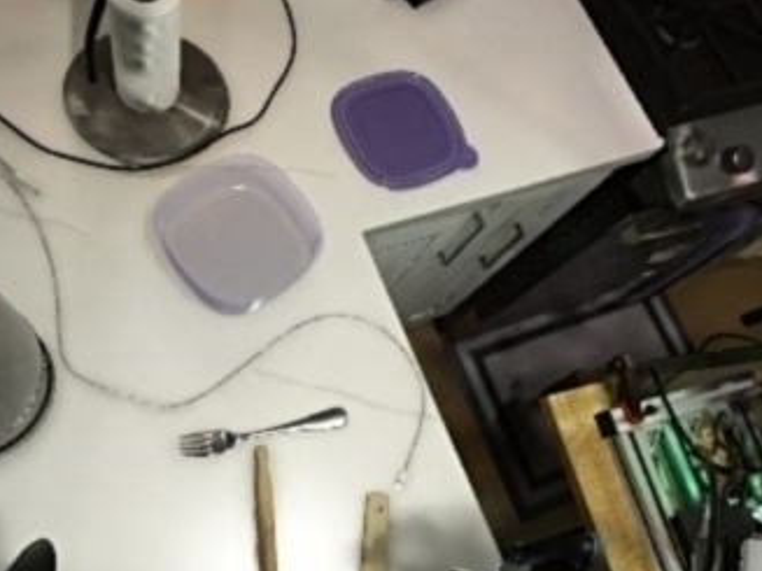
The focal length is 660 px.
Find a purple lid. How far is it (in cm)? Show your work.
Position in the image: (392, 152)
Endpoints: (367, 77), (429, 184)
Apparent size = √((429 − 367)² + (184 − 77)²) = 124 px
Real size ≈ 17.2 cm
Depth = focal length × real size / apparent size = 660 × 17.2 / 124 = 91.5 cm
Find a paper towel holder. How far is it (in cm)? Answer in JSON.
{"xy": [166, 89], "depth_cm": 76.1}
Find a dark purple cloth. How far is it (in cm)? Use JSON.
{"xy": [725, 220], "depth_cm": 110.3}
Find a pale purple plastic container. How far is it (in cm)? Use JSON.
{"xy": [238, 215], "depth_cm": 78.5}
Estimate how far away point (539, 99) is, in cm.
94.9
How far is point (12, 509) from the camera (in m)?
0.63
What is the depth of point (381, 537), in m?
0.69
